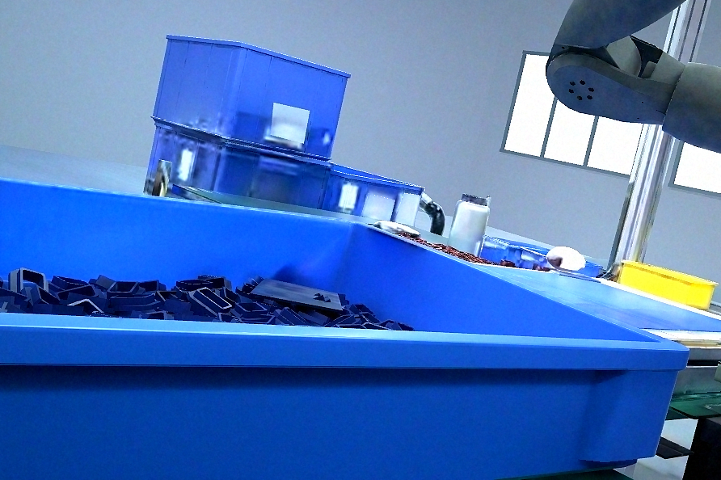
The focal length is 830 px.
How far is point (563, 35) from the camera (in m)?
1.071
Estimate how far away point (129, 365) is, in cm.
27.8
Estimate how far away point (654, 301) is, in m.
1.493
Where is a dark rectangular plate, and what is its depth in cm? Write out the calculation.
Pixel: (287, 296)
Edges: (256, 286), (340, 302)
Size in pixels = sqrt((340 - 256)^2 + (302 - 286)^2) = 86 px
Actual size ≈ 6.7 cm
Depth = focal length * actual size / size in pixels = 830 * 6.7 / 86 = 64.7 cm
